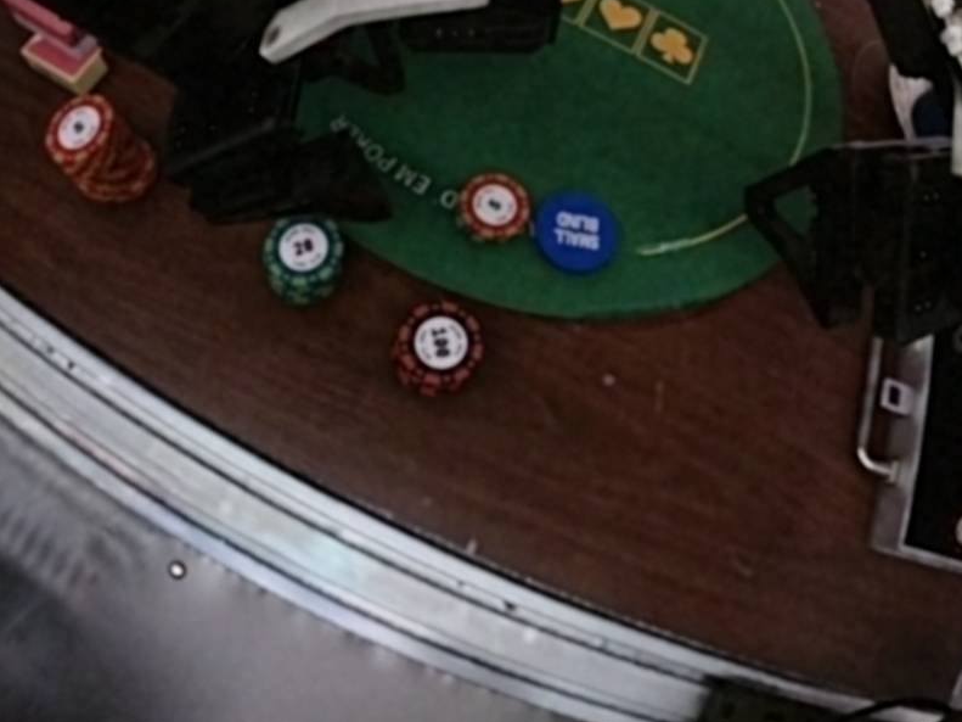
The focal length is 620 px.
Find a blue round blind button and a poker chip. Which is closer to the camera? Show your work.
Blue round blind button: at (569, 216), depth ≈ 35.2 cm
Poker chip: at (443, 329), depth ≈ 29.0 cm
Comparison: 29.0 < 35.2
Answer: poker chip
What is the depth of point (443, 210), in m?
0.341
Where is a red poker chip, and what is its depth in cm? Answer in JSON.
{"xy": [85, 121], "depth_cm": 23.7}
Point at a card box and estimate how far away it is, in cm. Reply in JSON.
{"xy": [50, 60], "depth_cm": 27.8}
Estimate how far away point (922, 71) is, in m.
0.178
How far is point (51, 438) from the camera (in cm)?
25.8
